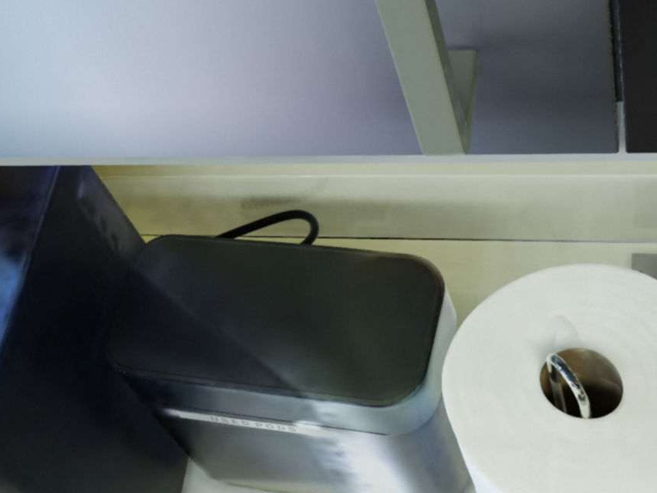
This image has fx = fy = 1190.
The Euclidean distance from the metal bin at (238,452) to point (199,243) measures 17.1 centimetres.
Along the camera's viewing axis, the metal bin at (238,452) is 92.4 centimetres out.
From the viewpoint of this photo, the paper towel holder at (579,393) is 60.6 centimetres away.
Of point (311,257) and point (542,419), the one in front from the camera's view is point (542,419).
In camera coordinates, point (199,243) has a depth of 87.4 centimetres.
